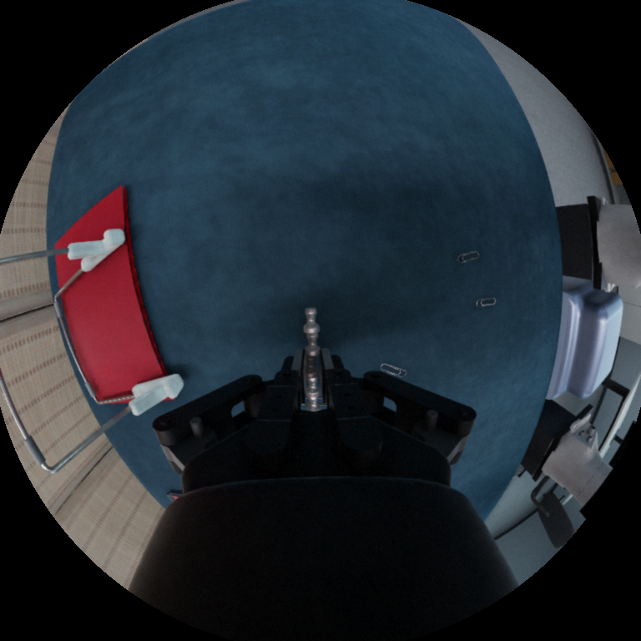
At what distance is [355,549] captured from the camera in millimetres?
15

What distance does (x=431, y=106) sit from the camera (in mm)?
139

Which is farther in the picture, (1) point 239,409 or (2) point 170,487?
(2) point 170,487

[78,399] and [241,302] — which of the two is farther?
[78,399]

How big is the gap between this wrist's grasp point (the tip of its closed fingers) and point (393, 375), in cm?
9.0

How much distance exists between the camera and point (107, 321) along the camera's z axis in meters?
0.166

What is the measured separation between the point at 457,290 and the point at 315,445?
0.619 feet

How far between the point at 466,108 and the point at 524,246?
6.78 inches

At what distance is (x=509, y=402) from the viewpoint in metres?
0.224

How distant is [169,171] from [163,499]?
0.491 m

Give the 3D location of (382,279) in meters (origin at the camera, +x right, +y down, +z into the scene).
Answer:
(0.051, -0.034, 0.180)

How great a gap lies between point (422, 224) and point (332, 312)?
0.109 metres

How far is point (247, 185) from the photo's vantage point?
0.157 metres

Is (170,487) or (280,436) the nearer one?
(280,436)

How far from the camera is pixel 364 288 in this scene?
181mm

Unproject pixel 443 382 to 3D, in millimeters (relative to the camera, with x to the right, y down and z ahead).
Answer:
(127, 64, 207)

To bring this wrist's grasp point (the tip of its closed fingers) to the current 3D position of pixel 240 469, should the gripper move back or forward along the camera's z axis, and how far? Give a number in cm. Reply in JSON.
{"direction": "back", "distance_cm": 10.0}

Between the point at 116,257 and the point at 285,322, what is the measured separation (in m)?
0.182

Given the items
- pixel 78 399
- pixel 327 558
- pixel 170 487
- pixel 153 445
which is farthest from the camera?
pixel 78 399

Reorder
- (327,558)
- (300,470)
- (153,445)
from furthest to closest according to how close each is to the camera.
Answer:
(153,445) > (300,470) > (327,558)

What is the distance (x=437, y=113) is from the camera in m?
0.141

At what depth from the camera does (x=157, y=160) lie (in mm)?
142

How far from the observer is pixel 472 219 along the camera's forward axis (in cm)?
16.9

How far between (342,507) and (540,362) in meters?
0.368

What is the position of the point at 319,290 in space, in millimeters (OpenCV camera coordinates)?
(-1, -23, 180)

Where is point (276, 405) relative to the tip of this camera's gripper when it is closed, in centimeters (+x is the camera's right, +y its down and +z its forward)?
(-1.1, 0.0, -7.5)

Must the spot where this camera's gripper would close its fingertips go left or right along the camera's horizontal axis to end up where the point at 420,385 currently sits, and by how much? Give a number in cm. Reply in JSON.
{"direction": "right", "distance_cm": 10.4}
